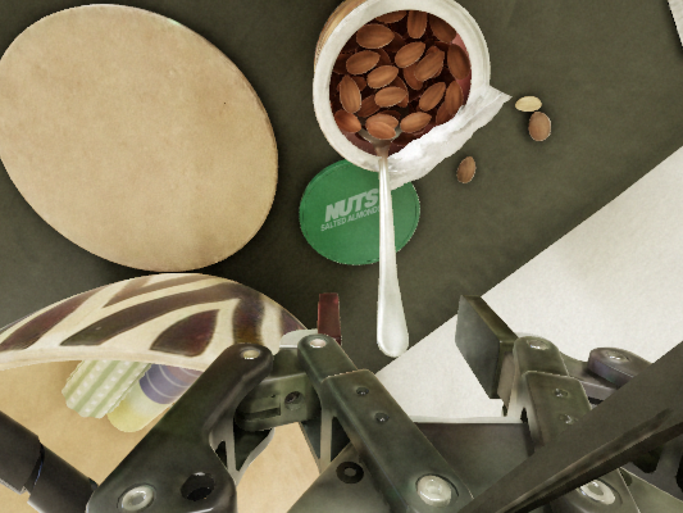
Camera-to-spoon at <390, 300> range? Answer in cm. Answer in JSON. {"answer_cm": 21.3}
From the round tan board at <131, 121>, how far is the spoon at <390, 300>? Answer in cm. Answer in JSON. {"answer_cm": 19.6}
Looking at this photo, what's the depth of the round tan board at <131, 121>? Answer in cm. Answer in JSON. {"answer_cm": 26.2}
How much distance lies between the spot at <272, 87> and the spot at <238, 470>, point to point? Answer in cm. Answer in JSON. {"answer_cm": 22.6}
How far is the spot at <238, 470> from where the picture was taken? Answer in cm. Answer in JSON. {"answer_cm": 10.4}
